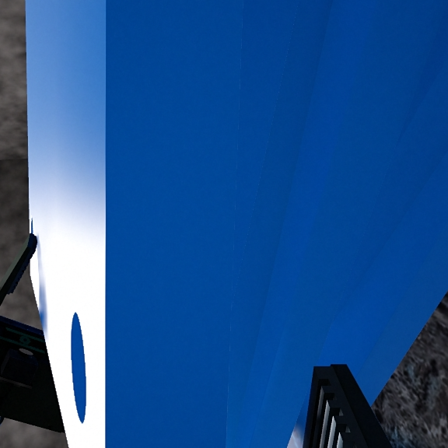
the blue slab at pixel [305, 285] left-right relation to gripper = Right.
pixel [399, 197] lateral offset from jaws = 13.5cm right.
range to pixel [47, 403] from gripper tips = 36.8cm.
planar TCP move to pixel [145, 436] = 0.2cm left, then 2.6cm down.
